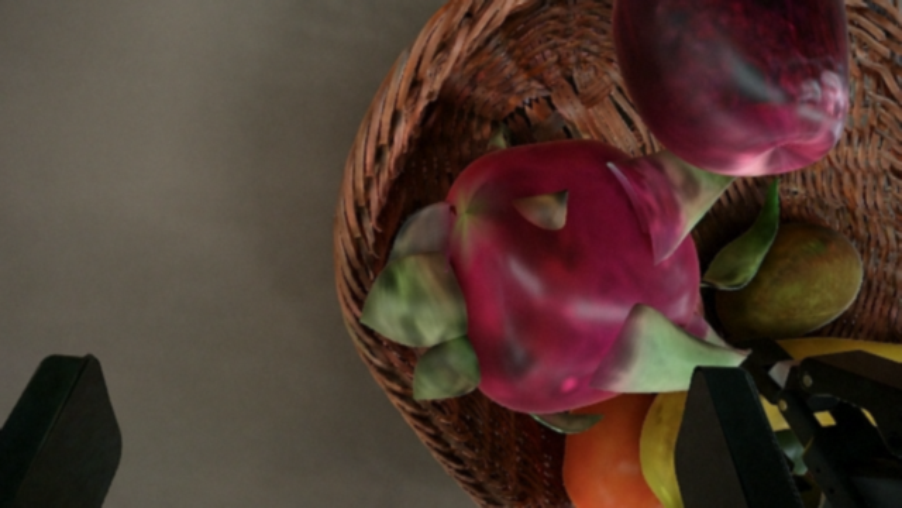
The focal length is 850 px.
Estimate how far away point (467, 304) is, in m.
0.286
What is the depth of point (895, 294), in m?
0.421
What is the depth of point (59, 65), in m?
0.303
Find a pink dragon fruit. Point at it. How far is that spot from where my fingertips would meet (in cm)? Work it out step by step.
Where the fingertips would meet: pixel (409, 352), depth ≈ 13.8 cm
Pink dragon fruit: pixel (505, 284), depth ≈ 27.2 cm
Ahead = object depth - fingertip depth = 27.2 - 13.8 = 13.4 cm
Right of the fingertips ≈ 2.4 cm
Down from the fingertips ≈ -0.6 cm
Distance = √(ahead² + right² + down²) = √(13.4² + 2.4² + (-0.6)²) = 13.6 cm
